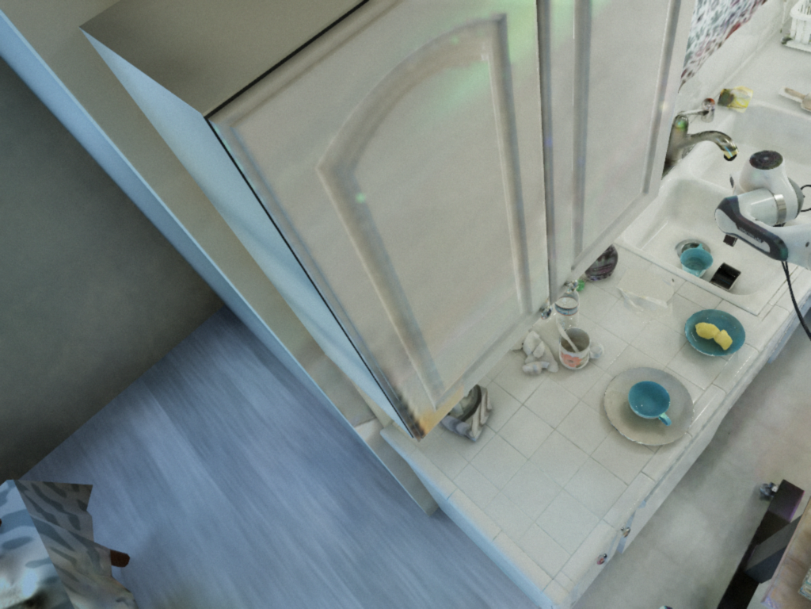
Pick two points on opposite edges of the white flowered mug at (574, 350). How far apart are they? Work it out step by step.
True size ≈ 11.3 cm
Endpoints: (562, 363), (589, 336)
Size in pixels = √((589 - 562)² + (363 - 336)²) = 38 px
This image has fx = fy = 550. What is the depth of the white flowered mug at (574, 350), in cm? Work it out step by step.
Depth = focal length · true size / size in pixels = 550 · 11.3 / 38 = 163.6 cm
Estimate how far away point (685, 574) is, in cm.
201.0
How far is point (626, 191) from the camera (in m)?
1.089
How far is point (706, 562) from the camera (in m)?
2.015
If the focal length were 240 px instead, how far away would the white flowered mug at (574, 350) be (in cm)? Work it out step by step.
Depth = focal length · true size / size in pixels = 240 · 11.3 / 38 = 71.4 cm
